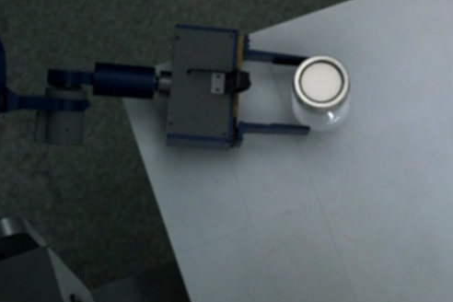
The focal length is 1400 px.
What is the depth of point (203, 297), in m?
1.792
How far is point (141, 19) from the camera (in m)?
2.546
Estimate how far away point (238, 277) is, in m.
1.802
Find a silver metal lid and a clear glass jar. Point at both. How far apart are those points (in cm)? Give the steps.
Silver metal lid: pixel (320, 89), depth: about 177.7 cm
Clear glass jar: pixel (318, 123), depth: about 182.7 cm
Gap in the image plane: about 4.6 cm
Depth gap = 182.7 - 177.7 = 5.0 cm
Distance = sqrt(gap in the image plane^2 + depth gap^2) = sqrt(4.6^2 + 5.0^2) = 6.8 cm
